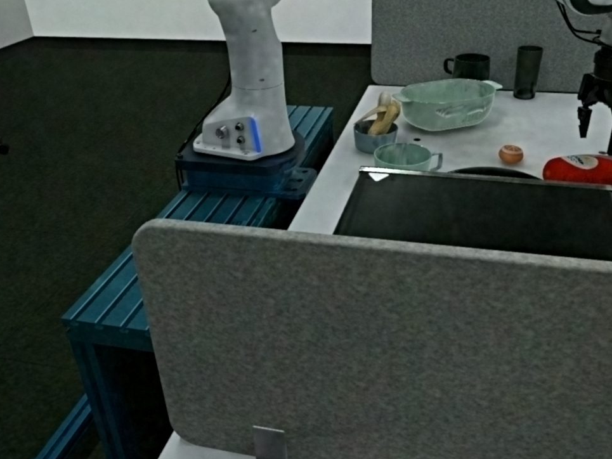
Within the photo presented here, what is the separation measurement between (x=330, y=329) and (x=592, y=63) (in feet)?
5.153

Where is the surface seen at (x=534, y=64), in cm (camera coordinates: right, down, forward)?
(67.8, -48.9, 172.4)

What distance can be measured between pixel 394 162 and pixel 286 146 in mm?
256

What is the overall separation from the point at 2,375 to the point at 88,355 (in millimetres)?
865

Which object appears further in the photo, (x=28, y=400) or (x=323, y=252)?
(x=28, y=400)

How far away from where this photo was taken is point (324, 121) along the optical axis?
67.03 inches

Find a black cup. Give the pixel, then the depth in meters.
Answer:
(529,77), 1.744 meters

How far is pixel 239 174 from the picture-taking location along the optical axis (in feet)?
4.113

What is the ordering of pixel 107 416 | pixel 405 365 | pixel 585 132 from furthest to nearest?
1. pixel 585 132
2. pixel 107 416
3. pixel 405 365

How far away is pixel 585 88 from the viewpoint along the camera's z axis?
121.4 cm

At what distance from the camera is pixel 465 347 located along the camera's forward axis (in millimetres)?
562

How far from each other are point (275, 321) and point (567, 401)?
0.292 meters

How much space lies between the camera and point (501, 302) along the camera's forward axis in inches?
20.72

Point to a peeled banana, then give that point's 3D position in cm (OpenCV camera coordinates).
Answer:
(392, 112), at (21.5, -29.1, 146.0)

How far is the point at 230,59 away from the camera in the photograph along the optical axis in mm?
1201

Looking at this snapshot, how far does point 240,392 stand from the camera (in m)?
0.675

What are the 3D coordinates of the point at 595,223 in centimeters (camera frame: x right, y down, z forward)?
(37.7, -0.8, 76.3)

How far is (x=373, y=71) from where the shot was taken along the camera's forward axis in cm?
195.3

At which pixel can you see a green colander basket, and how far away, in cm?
(433, 115), 152.7 cm

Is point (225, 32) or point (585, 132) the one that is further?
point (585, 132)
